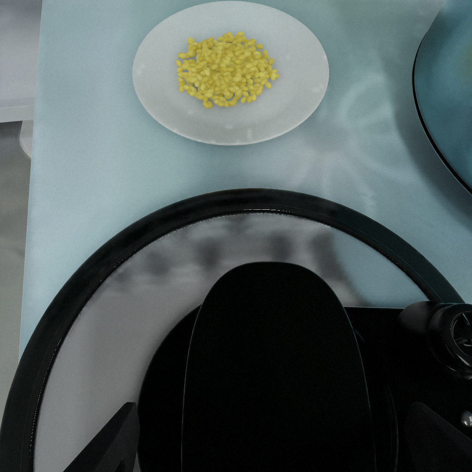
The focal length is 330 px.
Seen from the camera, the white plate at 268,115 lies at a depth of 25 centimetres.
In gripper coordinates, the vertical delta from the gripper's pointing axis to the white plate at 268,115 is 8 centimetres up.
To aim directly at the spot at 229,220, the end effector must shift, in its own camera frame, up.
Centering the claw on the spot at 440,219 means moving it 13 centimetres to the right and 2 centimetres up.
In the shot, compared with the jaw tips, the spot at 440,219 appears higher.
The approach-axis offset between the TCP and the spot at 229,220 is 9 centimetres.
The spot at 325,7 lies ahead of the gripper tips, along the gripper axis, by 30 centimetres.
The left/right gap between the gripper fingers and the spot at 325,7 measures 7 centimetres to the right.
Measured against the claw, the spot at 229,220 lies left.
